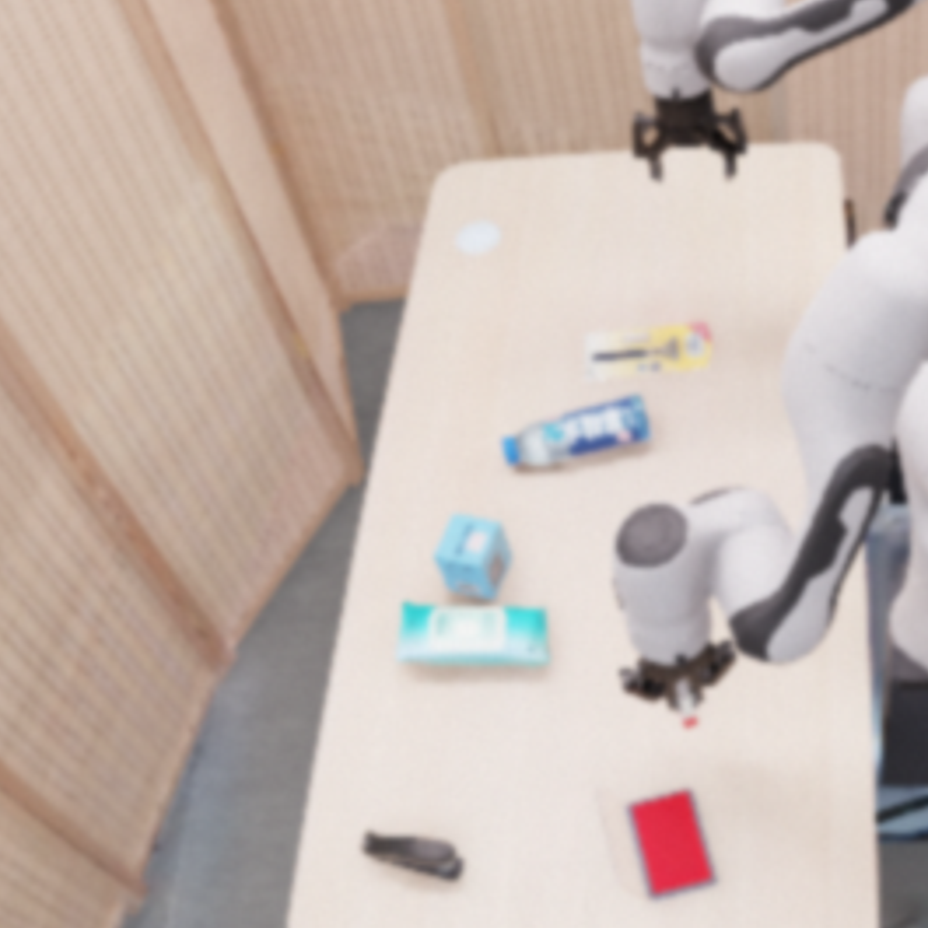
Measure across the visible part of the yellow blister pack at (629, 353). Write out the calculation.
True size ≈ 18.6 cm
Endpoints: (585, 358), (710, 344)
Size in pixels = √((710 − 585)² + (358 − 344)²) = 126 px
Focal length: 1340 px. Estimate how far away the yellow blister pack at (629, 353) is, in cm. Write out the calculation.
Depth = focal length × true size / size in pixels = 1340 × 18.6 / 126 = 197.8 cm
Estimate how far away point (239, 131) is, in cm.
239.5
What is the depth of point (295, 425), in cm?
256.5
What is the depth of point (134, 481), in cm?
218.5
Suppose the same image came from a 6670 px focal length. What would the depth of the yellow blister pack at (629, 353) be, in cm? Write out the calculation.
Depth = focal length × true size / size in pixels = 6670 × 18.6 / 126 = 984.6 cm
